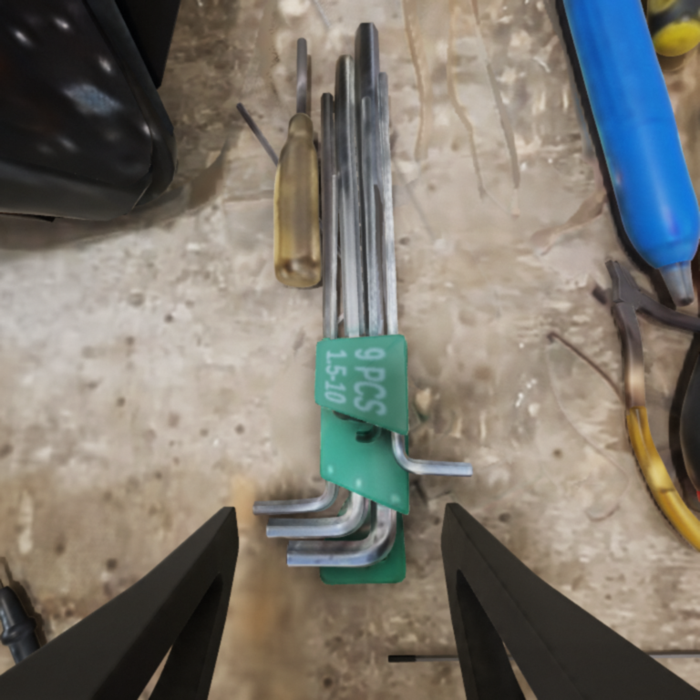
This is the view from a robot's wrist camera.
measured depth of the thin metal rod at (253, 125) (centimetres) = 20
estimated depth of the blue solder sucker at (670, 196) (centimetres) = 16
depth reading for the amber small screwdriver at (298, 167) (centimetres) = 18
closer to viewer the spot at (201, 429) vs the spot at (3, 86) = spot at (3, 86)
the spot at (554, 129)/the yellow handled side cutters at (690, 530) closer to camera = yellow handled side cutters at (690, 530)
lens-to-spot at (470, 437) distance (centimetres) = 18
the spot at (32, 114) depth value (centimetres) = 12
